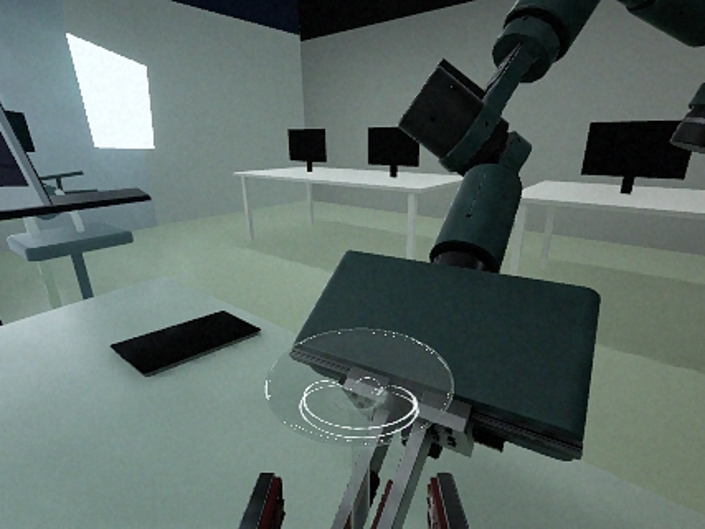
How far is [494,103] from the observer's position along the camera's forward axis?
0.902ft

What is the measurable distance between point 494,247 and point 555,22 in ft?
0.668

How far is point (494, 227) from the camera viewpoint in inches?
9.06

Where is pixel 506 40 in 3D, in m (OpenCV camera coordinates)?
(0.126, -0.183, 0.292)

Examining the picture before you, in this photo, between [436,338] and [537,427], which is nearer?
[537,427]

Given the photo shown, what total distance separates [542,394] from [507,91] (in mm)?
234

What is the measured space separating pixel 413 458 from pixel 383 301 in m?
0.082

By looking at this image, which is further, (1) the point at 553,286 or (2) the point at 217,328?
(2) the point at 217,328

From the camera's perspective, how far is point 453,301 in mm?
196

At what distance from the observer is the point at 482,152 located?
272 mm

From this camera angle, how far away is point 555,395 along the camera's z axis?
0.151 metres

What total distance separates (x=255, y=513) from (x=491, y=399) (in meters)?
0.104

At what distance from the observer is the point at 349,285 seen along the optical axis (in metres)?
0.227

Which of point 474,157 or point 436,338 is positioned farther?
point 474,157

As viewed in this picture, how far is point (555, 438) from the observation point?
0.147m

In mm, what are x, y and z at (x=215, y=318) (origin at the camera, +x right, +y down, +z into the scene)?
(-264, 104, 719)

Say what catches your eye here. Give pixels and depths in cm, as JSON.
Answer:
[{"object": "black rectangular slab", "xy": [141, 357], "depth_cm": 59.4}, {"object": "clear stemmed glass", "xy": [314, 382], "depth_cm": 12.8}]

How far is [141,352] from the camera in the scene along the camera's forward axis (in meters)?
0.608
